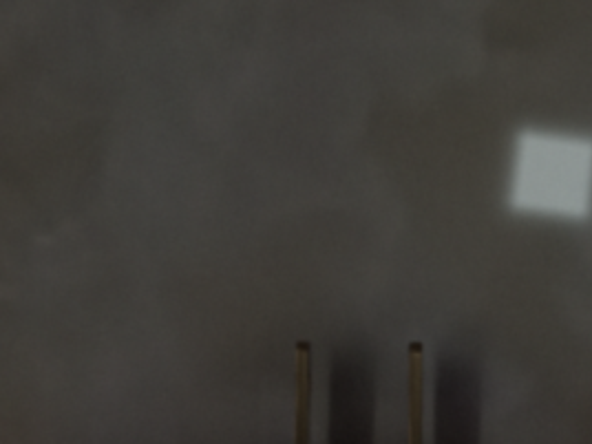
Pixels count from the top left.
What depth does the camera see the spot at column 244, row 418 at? The spot at column 244, row 418 sits about 0.142 m away.
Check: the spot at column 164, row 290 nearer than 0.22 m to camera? yes
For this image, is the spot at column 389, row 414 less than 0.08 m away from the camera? no
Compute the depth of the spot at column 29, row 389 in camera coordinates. Around 0.144 m.
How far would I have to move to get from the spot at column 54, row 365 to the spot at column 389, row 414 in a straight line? About 0.041 m apart.
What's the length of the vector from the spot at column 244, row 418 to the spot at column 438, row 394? About 0.024 m.
